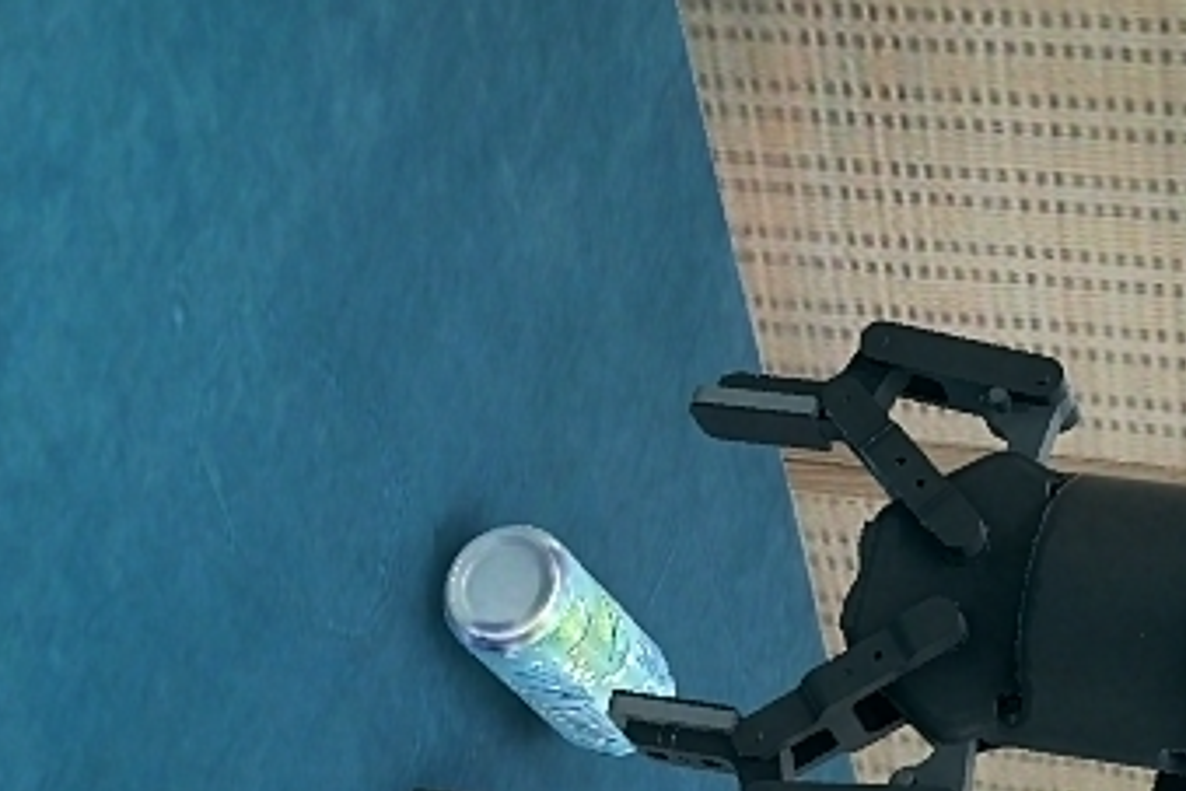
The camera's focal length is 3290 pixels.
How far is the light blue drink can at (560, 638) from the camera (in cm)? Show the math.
Actual size: about 5.7 cm
Edges: (511, 688), (608, 591)
Size in pixels = sqrt((608 - 511)^2 + (688 - 591)^2) = 137 px
Depth = focal length * actual size / size in pixels = 3290 * 5.7 / 137 = 136.9 cm
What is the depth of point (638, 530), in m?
1.530
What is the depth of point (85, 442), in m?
1.088
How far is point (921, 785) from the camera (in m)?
0.854
